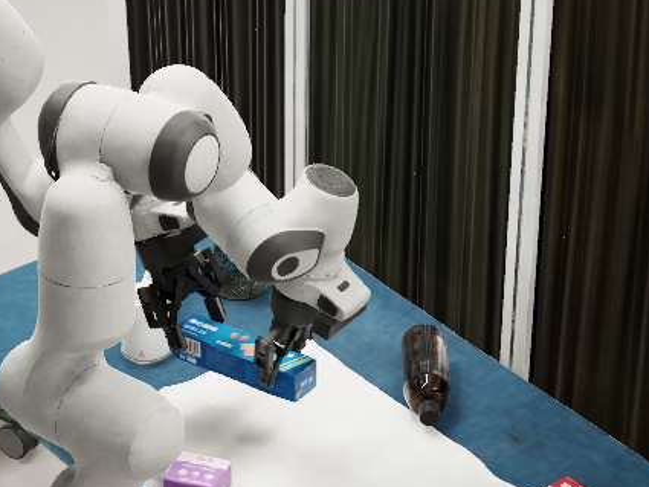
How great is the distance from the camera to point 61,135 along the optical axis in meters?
2.895

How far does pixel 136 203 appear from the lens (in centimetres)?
337.3

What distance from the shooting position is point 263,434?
11.615ft

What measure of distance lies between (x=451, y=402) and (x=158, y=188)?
35.43 inches

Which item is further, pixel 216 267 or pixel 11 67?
pixel 216 267

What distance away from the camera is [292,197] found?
10.633ft

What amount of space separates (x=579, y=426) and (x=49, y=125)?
1.016 metres

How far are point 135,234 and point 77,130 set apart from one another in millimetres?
573

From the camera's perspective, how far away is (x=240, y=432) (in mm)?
3543

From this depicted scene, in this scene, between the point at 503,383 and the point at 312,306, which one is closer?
the point at 312,306

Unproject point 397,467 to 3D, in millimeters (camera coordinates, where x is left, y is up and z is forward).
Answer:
(-99, -304, 3482)

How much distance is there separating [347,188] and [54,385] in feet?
1.657

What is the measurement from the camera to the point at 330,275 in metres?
3.323

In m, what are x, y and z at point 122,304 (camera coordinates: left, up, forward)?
(0.227, -0.069, 2.900)

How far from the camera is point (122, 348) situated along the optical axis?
372.9 centimetres

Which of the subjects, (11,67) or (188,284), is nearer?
(11,67)

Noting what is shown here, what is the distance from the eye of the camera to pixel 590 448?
3533 mm
